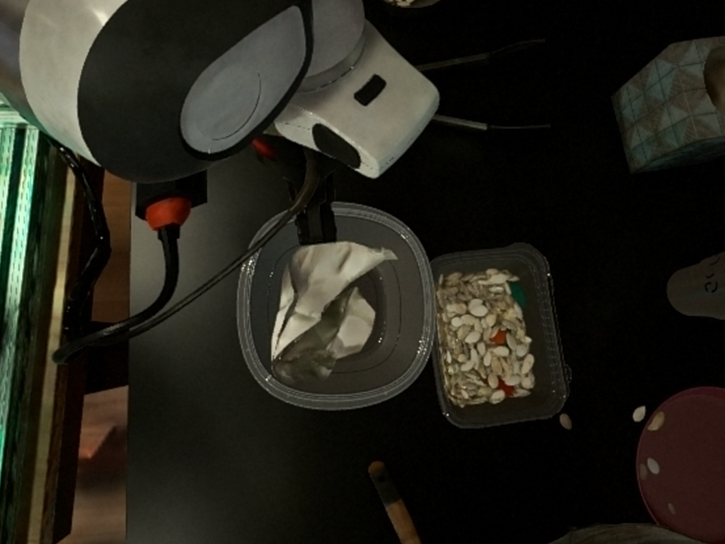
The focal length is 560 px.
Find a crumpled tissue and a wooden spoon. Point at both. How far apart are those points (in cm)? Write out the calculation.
Crumpled tissue: at (311, 275), depth ≈ 52.1 cm
Wooden spoon: at (396, 509), depth ≈ 61.4 cm
Offset across the image ≈ 27.3 cm
Depth offset = 61.4 − 52.1 = 9.3 cm
Distance = √(offset across the image² + depth offset²) = √(27.3² + 9.3²) = 28.8 cm
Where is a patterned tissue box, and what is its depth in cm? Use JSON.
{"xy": [662, 116], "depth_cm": 62.1}
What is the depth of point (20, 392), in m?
0.544
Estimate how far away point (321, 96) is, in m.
0.295
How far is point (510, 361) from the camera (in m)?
0.629
